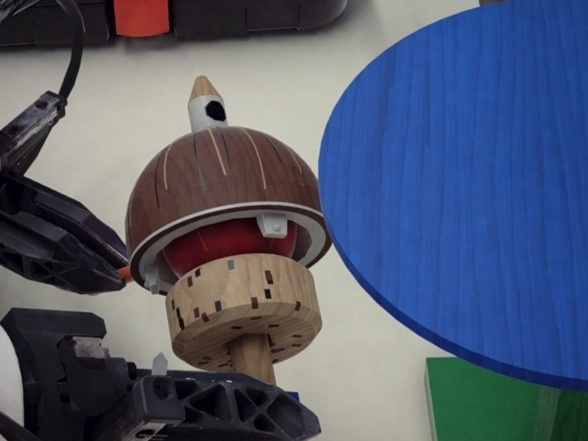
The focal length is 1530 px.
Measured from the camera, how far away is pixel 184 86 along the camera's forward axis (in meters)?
0.871

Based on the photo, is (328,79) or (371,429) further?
(328,79)

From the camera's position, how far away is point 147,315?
29.41 inches

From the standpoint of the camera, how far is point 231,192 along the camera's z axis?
487mm

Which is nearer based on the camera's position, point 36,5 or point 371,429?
point 371,429

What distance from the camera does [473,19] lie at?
0.393 metres

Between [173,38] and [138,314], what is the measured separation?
21.8 centimetres

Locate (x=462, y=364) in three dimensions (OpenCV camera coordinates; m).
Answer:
(0.078, 0.067, 0.706)

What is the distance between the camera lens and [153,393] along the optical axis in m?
0.400

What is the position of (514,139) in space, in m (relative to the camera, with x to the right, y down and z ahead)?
(0.052, -0.019, 0.360)

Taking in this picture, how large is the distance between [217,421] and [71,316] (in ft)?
0.172

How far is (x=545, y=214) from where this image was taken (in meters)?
0.342

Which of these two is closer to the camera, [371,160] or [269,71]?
[371,160]

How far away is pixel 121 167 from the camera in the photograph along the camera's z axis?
2.698ft

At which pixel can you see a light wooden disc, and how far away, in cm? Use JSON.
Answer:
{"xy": [275, 299], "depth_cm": 48.2}

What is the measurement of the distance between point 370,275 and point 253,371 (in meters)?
0.163

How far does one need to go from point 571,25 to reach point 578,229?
7.4cm

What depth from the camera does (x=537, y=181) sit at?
34.9 centimetres
